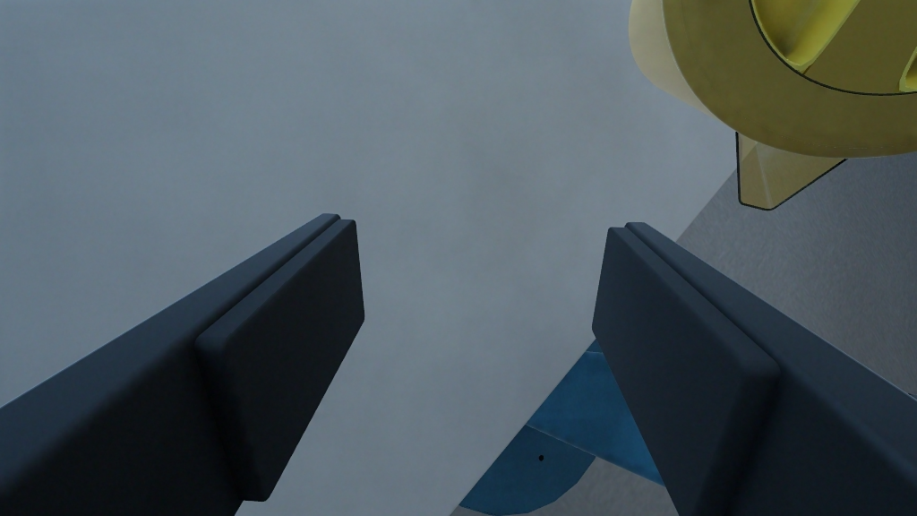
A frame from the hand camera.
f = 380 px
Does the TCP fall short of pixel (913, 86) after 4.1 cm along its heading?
yes
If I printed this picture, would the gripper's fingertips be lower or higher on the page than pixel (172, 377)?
higher
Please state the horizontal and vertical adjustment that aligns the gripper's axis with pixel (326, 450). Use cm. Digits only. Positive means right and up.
(-11.6, -22.2)
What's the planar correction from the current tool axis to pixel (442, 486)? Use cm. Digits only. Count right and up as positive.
(-2.7, -27.4)
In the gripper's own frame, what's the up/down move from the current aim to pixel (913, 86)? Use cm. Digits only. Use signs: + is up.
3.6
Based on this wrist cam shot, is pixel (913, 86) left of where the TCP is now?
no
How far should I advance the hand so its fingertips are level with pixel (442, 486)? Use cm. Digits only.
15.8
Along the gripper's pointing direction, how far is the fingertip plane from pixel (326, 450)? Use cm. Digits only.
14.5
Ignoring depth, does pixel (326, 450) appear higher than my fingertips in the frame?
no
